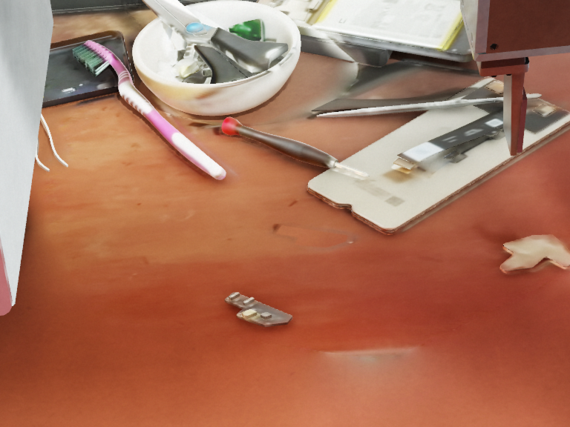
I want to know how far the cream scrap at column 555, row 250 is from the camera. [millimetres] 1088 millimeters
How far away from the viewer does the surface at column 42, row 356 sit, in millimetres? 1050 millimeters
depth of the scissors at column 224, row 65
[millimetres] 1227 millimeters
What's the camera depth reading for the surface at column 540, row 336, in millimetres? 1034 millimeters
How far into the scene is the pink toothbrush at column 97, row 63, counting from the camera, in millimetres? 1277 millimeters
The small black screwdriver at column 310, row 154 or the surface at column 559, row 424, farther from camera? The small black screwdriver at column 310, row 154
